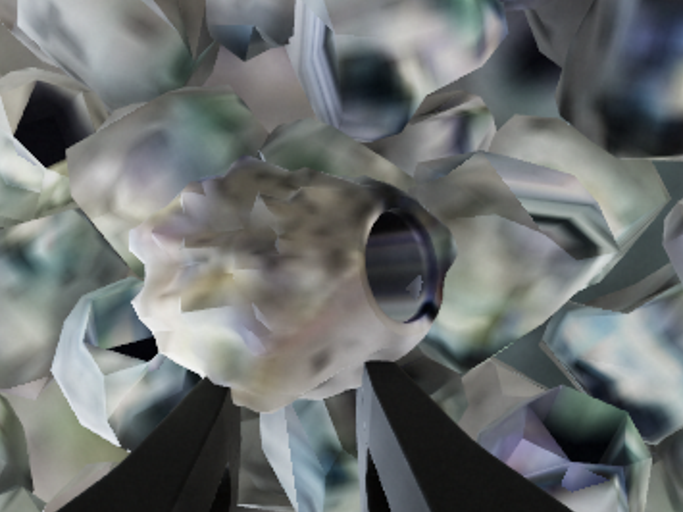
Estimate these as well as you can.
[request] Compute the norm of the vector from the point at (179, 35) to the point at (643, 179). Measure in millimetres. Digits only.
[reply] 99
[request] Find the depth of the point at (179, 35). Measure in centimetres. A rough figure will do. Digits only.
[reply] 12
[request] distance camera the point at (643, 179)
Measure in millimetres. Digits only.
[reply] 137
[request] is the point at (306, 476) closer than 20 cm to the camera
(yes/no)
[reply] Yes.
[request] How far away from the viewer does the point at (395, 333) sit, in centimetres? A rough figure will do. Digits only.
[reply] 8
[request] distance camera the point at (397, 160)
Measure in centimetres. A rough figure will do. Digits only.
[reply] 14
